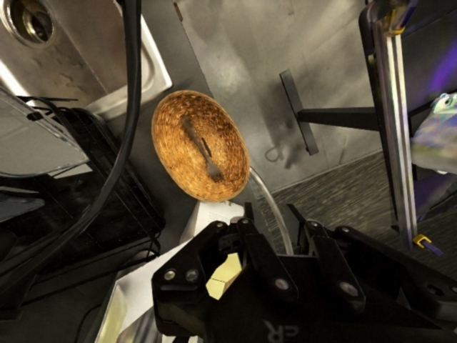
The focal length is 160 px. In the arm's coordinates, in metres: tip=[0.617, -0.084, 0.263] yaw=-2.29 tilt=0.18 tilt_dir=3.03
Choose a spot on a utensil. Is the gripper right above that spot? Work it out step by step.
Utensil: pixel (213, 168)
Spot straight below the gripper: (243, 159)
Error right in the picture ≈ -0.062 m
Error up in the picture ≈ -0.026 m
Picture right, in the arm's axes = (cos(yaw), sin(yaw)) = (cos(-2.29), sin(-2.29)) = (-0.659, -0.752)
Picture up, in the arm's axes = (-sin(yaw), cos(yaw)) = (0.752, -0.659)
Move = error right × picture right + error up × picture up = -0.062 × (-0.659, -0.752) + (-0.026) × (0.752, -0.659) = (0.021, 0.064) m
Target = tip + move = (0.617, -0.084) + (0.021, 0.064) = (0.638, -0.020) m
Distance to move = √(0.021² + 0.064²) = 0.067 m
Lined up (within 0.02 m)? 0.067 ≥ 0.02, so no
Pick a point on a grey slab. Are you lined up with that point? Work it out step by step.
Grey slab: pixel (14, 205)
Spot straight below the gripper: (243, 159)
Error right in the picture ≈ -0.418 m
Error up in the picture ≈ -0.069 m
Picture right, in the arm's axes = (cos(yaw), sin(yaw)) = (cos(-2.29), sin(-2.29)) = (-0.659, -0.752)
Picture up, in the arm's axes = (-sin(yaw), cos(yaw)) = (0.752, -0.659)
Move = error right × picture right + error up × picture up = -0.418 × (-0.659, -0.752) + (-0.069) × (0.752, -0.659) = (0.224, 0.360) m
Target = tip + move = (0.617, -0.084) + (0.224, 0.360) = (0.841, 0.276) m
Distance to move = √(0.224² + 0.360²) = 0.424 m
Lined up (within 0.02 m)? 0.424 ≥ 0.02, so no
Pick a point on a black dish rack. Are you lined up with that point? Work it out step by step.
Black dish rack: pixel (118, 192)
Spot straight below the gripper: (243, 159)
Error right in the picture ≈ -0.211 m
Error up in the picture ≈ -0.031 m
Picture right, in the arm's axes = (cos(yaw), sin(yaw)) = (cos(-2.29), sin(-2.29)) = (-0.659, -0.752)
Picture up, in the arm's axes = (-sin(yaw), cos(yaw)) = (0.752, -0.659)
Move = error right × picture right + error up × picture up = -0.211 × (-0.659, -0.752) + (-0.031) × (0.752, -0.659) = (0.116, 0.179) m
Target = tip + move = (0.617, -0.084) + (0.116, 0.179) = (0.733, 0.095) m
Distance to move = √(0.116² + 0.179²) = 0.213 m
Lined up (within 0.02 m)? 0.213 ≥ 0.02, so no
